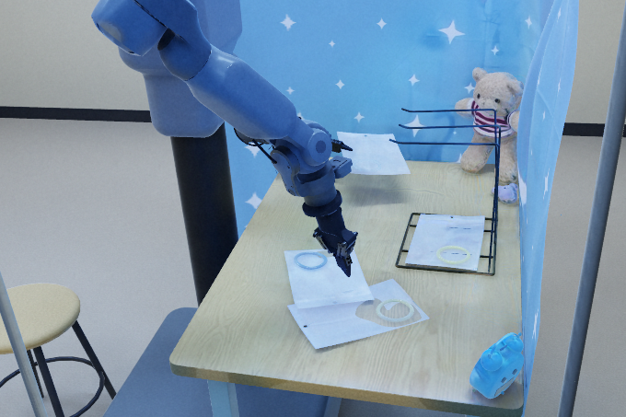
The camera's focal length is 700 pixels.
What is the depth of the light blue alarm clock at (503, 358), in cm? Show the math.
Actual size ≈ 12.0 cm
Opposite edges: (481, 393), (520, 332)
Apparent size = √((520 − 481)² + (393 − 332)²) = 72 px
Depth = focal length × actual size ÷ apparent size = 700 × 12.0 ÷ 72 = 116.7 cm
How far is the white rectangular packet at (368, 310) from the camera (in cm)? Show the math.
Actual size ≈ 23.7 cm
Opposite edges: (300, 328), (412, 299)
Apparent size = √((412 − 300)² + (328 − 299)²) = 116 px
Depth = focal length × actual size ÷ apparent size = 700 × 23.7 ÷ 116 = 143.0 cm
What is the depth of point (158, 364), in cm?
202.9
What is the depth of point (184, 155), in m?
1.621
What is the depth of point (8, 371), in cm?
240.4
